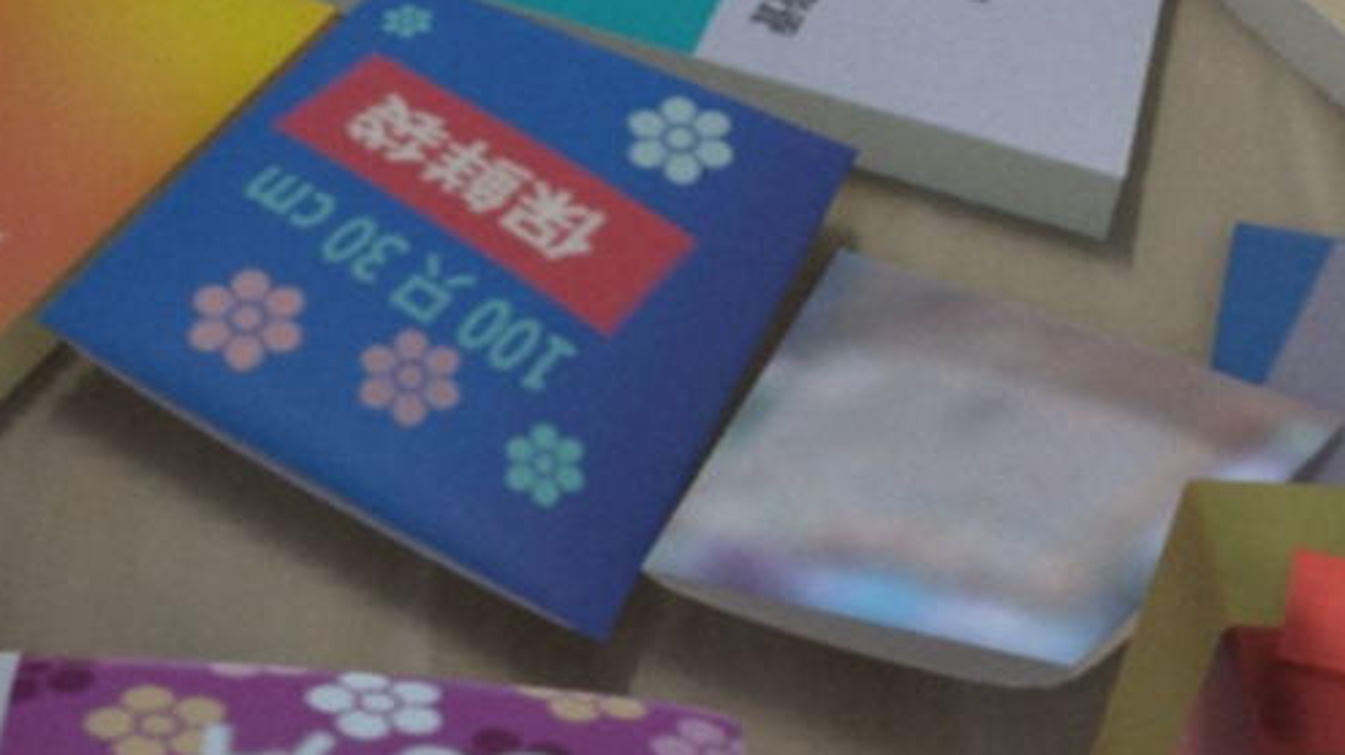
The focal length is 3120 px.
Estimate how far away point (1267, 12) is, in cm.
105.2
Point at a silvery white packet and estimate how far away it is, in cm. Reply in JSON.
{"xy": [944, 457], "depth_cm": 83.9}
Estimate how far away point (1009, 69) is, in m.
0.986
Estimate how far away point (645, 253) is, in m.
0.885
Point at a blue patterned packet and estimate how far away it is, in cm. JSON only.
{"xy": [539, 403], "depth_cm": 83.5}
